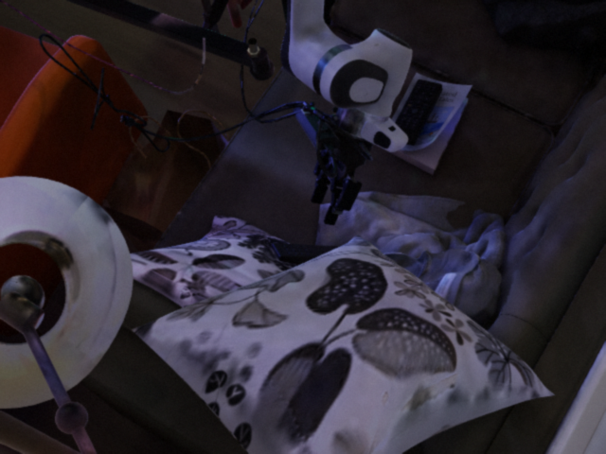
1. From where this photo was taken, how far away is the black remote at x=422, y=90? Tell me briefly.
Close to 1.98 m.
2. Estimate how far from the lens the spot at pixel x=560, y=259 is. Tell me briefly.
1.56 m or so.
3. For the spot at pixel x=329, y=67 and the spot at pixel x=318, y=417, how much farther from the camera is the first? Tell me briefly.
Something like 0.25 m.
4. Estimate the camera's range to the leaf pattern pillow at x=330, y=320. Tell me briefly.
Maybe 1.39 m.
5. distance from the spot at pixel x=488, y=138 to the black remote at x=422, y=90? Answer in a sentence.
That's roughly 0.17 m.
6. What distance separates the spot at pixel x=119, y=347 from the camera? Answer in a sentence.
Its depth is about 1.63 m.
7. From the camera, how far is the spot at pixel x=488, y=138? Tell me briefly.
Looks like 1.98 m.
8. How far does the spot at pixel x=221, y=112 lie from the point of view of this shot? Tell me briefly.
Somewhere near 2.58 m.
